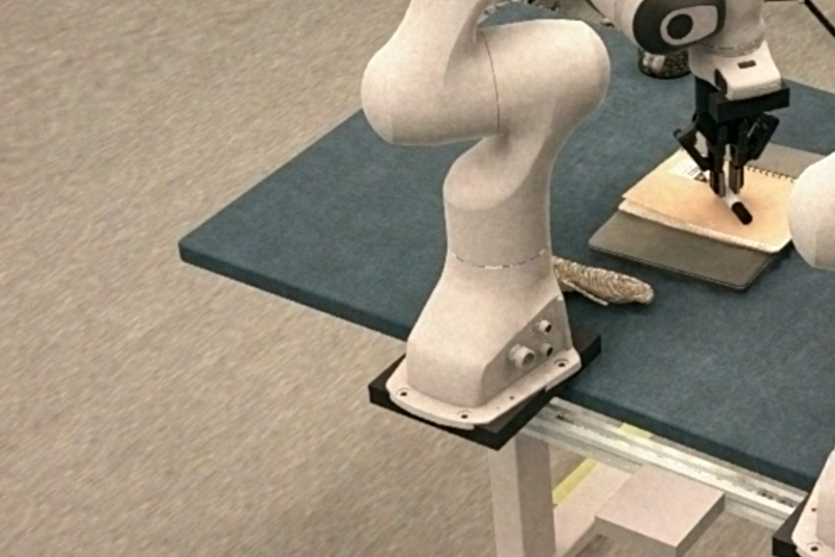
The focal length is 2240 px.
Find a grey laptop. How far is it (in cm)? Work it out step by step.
Pixel: (704, 269)
Edge pixels: (591, 237), (770, 267)
Size in the image = √((770 - 591)² + (267 - 237)²) = 181 px
Real size ≈ 21.9 cm
Distance from the camera = focal length × real size / size in the image = 2240 × 21.9 / 181 = 271.0 cm
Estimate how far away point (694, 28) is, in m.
2.490
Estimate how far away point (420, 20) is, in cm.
223.0
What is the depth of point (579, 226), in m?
2.722
